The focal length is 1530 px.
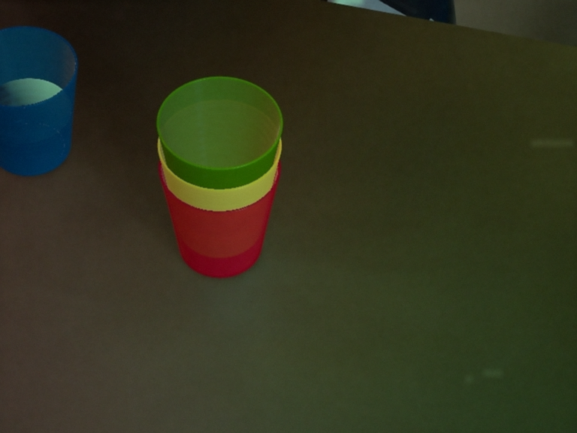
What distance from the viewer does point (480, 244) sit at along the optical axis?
1.045 meters

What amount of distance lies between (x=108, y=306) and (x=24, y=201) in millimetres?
110

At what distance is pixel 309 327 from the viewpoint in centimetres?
99.6

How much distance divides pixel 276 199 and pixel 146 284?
0.378ft

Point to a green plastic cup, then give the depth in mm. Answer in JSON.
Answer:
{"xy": [225, 111], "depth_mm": 982}

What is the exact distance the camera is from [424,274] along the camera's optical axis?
102.7cm

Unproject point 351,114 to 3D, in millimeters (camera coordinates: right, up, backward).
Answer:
(46, 75, -1121)

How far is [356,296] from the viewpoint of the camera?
1013 mm

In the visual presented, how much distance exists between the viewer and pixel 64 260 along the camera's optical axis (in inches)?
40.37

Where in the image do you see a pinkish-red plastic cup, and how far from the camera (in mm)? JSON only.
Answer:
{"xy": [241, 231], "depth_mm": 973}

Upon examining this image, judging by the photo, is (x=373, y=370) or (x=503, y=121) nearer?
(x=373, y=370)

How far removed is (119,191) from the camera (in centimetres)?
106.6

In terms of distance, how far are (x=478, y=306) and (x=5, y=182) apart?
0.338 meters

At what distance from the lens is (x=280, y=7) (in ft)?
3.913

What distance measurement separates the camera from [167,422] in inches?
37.25

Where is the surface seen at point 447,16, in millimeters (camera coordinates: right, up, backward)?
(186, 233, -1789)

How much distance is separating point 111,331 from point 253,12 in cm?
31.9

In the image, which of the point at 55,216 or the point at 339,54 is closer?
the point at 55,216

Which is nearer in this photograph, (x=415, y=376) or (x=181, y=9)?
(x=415, y=376)
